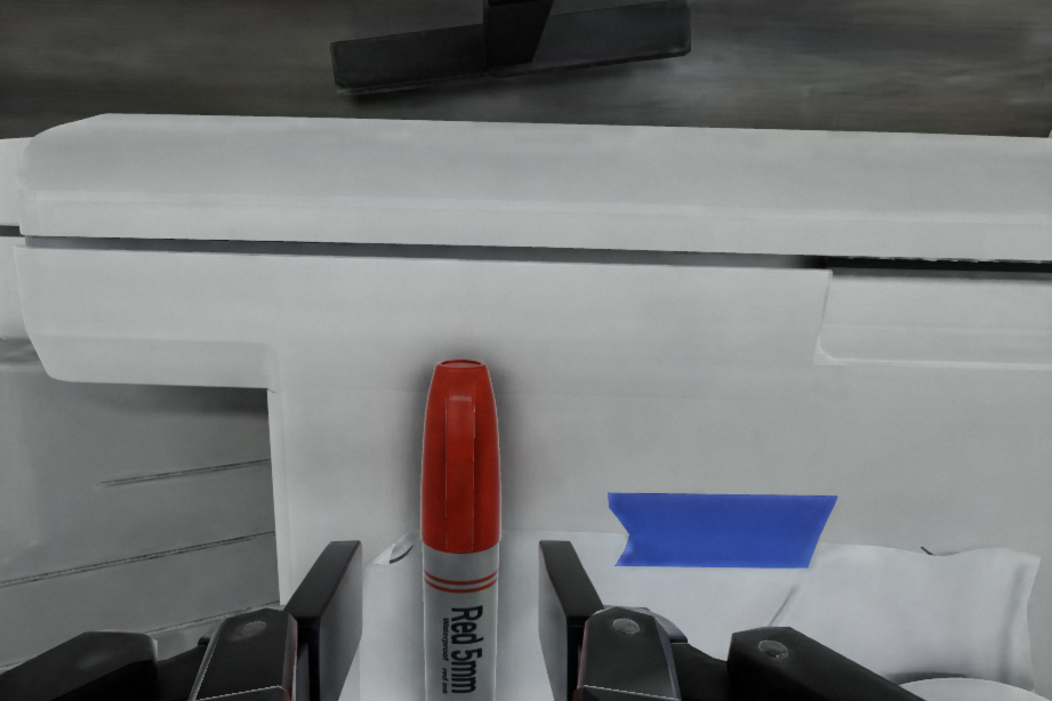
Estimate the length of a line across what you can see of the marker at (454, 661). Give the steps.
Actual span ~ 2.1 cm
Edges: (425, 661), (495, 661)
Span in pixels = 495 - 425 = 70 px
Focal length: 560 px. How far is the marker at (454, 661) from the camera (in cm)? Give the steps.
Depth = focal length * actual span / span in pixels = 560 * 2.1 / 70 = 16.8 cm
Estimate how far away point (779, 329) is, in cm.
15.4
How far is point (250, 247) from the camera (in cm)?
15.3
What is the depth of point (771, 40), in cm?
104.0
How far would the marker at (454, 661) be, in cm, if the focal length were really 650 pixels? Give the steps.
Depth = focal length * actual span / span in pixels = 650 * 2.1 / 70 = 19.5 cm
